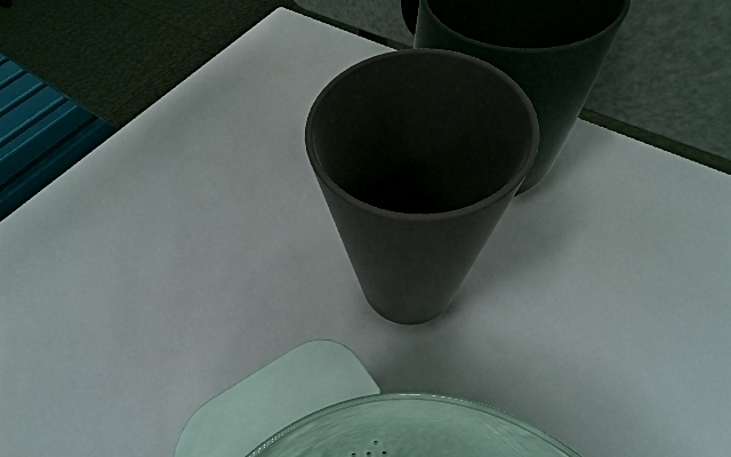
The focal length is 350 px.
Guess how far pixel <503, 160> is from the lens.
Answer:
~5 in
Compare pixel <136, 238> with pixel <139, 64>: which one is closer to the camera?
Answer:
Pixel <136, 238>
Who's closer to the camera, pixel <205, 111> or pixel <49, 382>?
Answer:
Pixel <49, 382>
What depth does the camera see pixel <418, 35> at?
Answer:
~8 in
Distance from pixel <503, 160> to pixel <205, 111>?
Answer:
~12 in
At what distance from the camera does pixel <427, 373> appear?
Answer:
~8 in
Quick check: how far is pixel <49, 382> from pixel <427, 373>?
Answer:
~10 in
